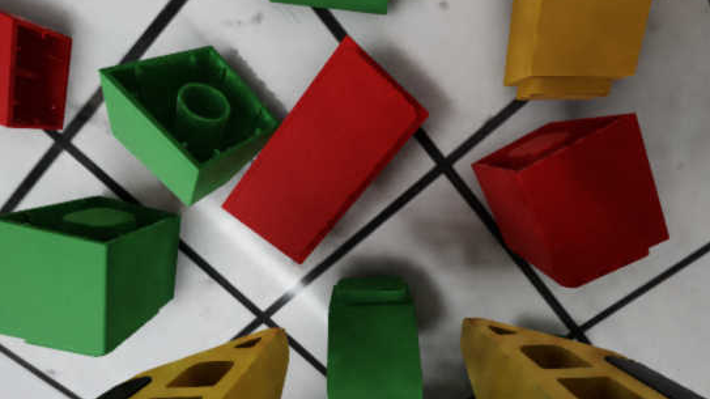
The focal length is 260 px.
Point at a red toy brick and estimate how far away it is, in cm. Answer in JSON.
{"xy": [332, 126], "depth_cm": 7.3}
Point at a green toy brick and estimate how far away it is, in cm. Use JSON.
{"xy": [361, 364], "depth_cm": 8.9}
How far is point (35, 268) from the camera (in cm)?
7.5
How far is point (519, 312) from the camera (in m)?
0.116
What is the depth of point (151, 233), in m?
0.089
